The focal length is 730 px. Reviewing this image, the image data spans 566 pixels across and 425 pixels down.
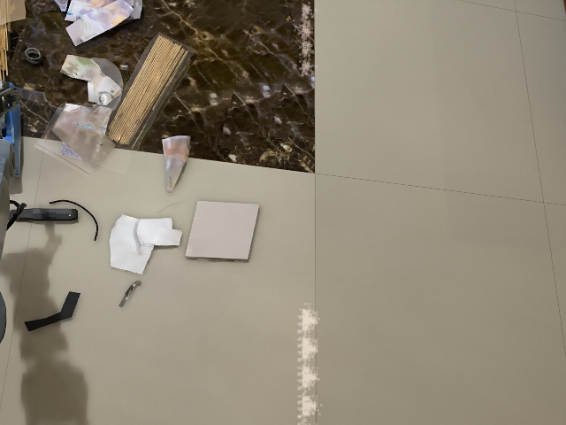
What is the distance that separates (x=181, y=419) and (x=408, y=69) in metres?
1.047

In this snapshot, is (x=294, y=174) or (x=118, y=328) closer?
(x=118, y=328)

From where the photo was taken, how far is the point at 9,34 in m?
1.653

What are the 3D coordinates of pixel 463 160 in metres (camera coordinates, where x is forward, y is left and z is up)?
(1.818, -0.454, 0.130)

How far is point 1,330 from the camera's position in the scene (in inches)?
32.37

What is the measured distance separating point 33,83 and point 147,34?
0.293 m

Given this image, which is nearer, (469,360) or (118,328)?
(118,328)

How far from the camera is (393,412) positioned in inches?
59.72

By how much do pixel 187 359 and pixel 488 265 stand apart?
742 millimetres

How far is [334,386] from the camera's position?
150.9 cm

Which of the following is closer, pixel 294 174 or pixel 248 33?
pixel 294 174

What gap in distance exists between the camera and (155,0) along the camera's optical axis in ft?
5.860

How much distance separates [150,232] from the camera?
1533 mm

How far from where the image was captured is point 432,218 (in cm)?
172.9

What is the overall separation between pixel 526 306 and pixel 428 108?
550 millimetres

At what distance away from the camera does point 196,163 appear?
1637mm

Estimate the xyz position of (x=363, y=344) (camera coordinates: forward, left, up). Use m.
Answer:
(1.560, -0.174, -0.284)
